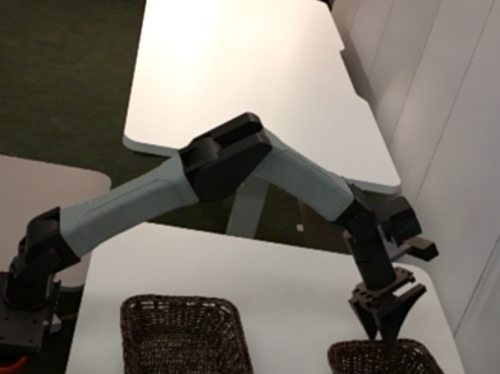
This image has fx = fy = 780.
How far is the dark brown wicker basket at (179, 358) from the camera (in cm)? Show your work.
True size ≈ 19.6 cm
Edge pixels: (122, 358), (250, 358)
Size in the image = 250 - 122 = 128 px
Depth = focal length × true size / size in the image = 780 × 19.6 / 128 = 119.4 cm
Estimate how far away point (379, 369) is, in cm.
133.3
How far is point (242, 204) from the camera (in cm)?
203.1
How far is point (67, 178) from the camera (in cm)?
211.2
